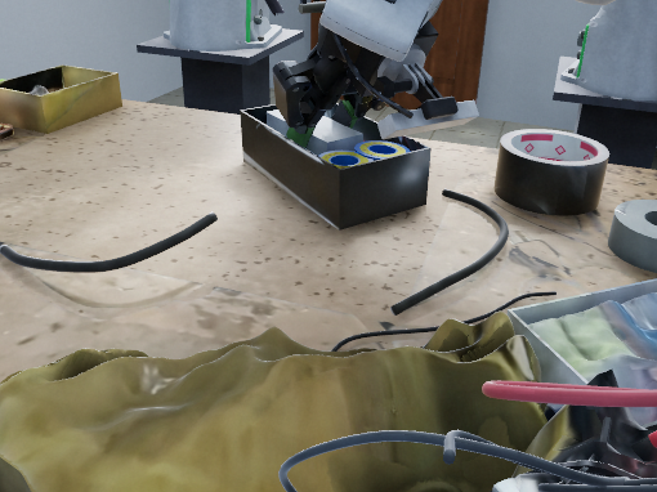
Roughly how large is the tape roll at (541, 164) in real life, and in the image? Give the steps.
True span ≈ 9.6 cm
Edges: (497, 163), (604, 181)
Span in the image = √((604 - 497)² + (181 - 163)²) = 109 px
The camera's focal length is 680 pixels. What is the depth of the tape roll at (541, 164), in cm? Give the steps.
Distance = focal length × true span / span in the image = 680 × 9.6 / 109 = 59.9 cm
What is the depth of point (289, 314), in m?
0.457
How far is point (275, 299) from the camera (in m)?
0.473
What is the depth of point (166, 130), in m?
0.774
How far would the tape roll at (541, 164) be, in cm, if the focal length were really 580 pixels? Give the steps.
Distance = focal length × true span / span in the image = 580 × 9.6 / 109 = 51.1 cm
